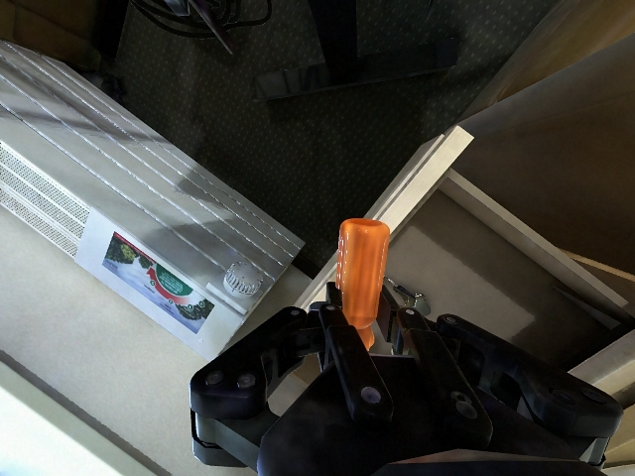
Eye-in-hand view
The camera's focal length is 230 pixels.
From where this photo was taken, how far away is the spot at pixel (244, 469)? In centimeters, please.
32.5
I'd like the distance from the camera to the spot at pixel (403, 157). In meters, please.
0.811
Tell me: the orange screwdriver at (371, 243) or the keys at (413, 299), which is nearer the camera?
orange screwdriver
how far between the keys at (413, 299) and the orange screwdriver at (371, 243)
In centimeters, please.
27.7
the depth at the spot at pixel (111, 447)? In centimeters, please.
26.2
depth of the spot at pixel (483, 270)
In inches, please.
13.3
